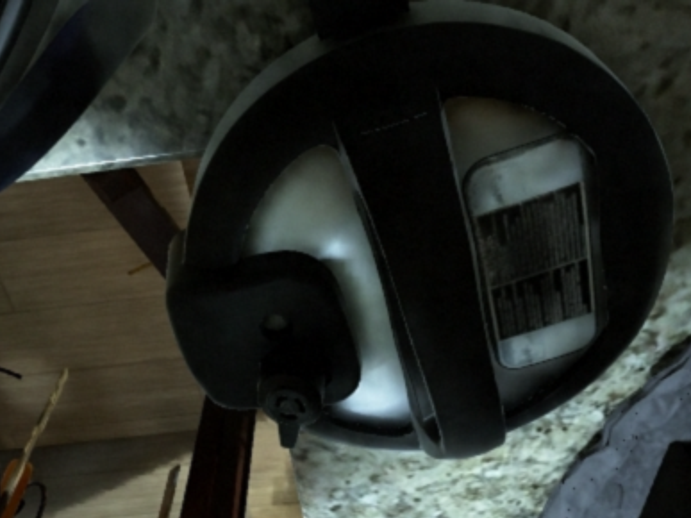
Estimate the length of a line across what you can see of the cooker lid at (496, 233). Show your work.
Physical span ≈ 20.8 cm
Endpoints: (189, 210), (671, 247)
Apparent span = √((671 − 189)² + (247 − 210)²) = 483 px
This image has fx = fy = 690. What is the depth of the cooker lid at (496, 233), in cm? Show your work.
Depth = focal length × physical span ÷ apparent span = 690 × 20.8 ÷ 483 = 29.7 cm
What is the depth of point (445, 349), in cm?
25.9
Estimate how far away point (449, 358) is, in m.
0.26
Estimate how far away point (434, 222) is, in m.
0.24
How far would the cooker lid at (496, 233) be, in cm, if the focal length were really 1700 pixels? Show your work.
Depth = focal length × physical span ÷ apparent span = 1700 × 20.8 ÷ 483 = 73.2 cm
